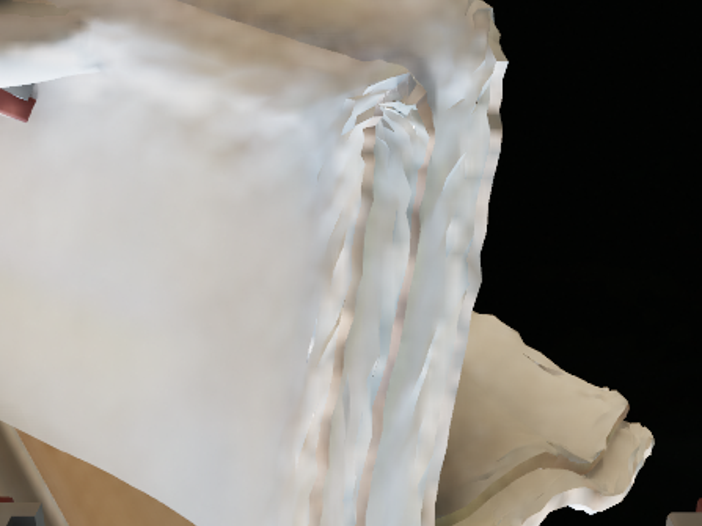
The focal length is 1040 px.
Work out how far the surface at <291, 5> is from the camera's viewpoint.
13.5 cm
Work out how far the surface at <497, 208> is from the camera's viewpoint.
36.1 cm
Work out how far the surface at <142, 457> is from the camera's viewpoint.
16.8 cm
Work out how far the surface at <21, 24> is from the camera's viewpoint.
14.3 cm
